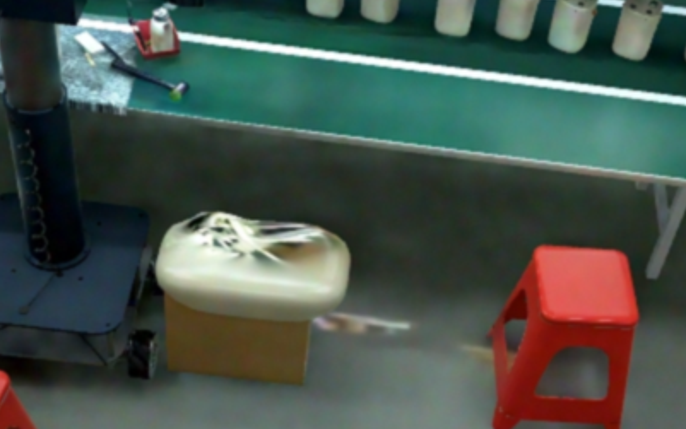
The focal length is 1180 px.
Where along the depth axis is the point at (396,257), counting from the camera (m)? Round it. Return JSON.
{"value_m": 3.9}
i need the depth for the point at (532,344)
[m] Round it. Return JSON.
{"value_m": 3.2}
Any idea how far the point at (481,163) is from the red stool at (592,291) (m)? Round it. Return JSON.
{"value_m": 1.1}
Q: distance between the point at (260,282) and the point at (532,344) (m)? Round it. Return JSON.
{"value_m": 0.8}
